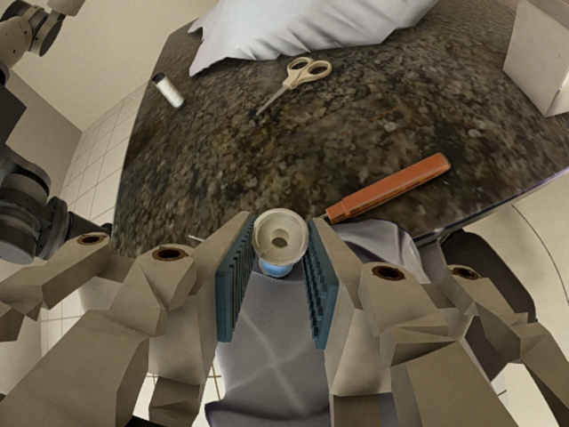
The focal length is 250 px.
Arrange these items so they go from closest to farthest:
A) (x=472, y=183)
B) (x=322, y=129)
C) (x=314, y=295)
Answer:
(x=314, y=295) → (x=472, y=183) → (x=322, y=129)

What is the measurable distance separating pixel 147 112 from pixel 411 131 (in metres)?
0.382

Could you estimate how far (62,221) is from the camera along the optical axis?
1.050ft

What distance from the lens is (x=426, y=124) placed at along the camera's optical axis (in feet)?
0.602

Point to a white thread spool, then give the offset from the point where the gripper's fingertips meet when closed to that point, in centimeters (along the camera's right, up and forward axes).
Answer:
(167, 85), offset (-15.2, 17.9, 17.5)

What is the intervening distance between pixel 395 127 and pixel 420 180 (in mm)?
59

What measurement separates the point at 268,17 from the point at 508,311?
0.347m

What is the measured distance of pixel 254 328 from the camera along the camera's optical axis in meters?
0.095

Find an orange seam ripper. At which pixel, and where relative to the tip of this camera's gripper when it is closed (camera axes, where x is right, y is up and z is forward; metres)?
[351, 208], offset (0.048, 0.014, 0.067)

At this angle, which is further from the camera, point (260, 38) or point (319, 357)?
point (260, 38)

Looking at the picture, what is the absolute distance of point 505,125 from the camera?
157 mm

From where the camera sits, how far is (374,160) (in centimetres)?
18.5

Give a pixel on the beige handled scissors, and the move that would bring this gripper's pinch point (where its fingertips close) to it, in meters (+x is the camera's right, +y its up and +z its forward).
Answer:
[293,76], offset (0.012, 0.163, 0.149)

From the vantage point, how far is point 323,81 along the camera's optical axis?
242 mm

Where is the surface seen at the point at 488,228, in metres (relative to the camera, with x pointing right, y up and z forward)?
(0.688, -0.049, 0.649)

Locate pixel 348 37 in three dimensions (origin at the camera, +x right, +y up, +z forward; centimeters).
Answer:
(7.7, 21.2, 24.5)

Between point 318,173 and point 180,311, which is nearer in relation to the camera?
point 180,311

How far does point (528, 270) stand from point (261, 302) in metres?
0.792

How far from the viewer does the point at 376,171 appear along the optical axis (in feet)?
0.595

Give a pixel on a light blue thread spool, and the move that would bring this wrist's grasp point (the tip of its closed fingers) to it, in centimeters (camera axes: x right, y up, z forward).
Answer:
[276, 256], offset (-0.1, -0.4, -1.4)

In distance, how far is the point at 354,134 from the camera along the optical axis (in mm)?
201
